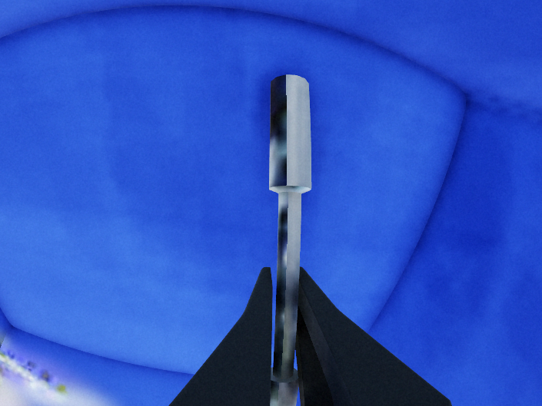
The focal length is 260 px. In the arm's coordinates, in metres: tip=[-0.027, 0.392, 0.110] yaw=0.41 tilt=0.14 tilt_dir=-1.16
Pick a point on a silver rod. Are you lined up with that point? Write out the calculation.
Silver rod: pixel (284, 157)
Going straight down, the gripper lands at: (276, 210)
Gap right in the picture ≈ -0.001 m
Gap up in the picture ≈ 0.046 m
Picture right, in the arm's axes = (cos(yaw), sin(yaw)) = (cos(0.41), sin(0.41)) = (0.917, 0.399)
Picture up, in the arm's axes = (-sin(yaw), cos(yaw)) = (-0.399, 0.917)
Move = gap right × picture right + gap up × picture up = -0.001 × (0.917, 0.399) + 0.046 × (-0.399, 0.917) = (-0.019, 0.042) m
New position = tip + move = (-0.027, 0.392) + (-0.019, 0.042) = (-0.046, 0.434) m
Length of the move = √((-0.019)² + 0.042²) = 0.046 m
Lined up (within 0.02 m)? 0.046 ≥ 0.02, so no
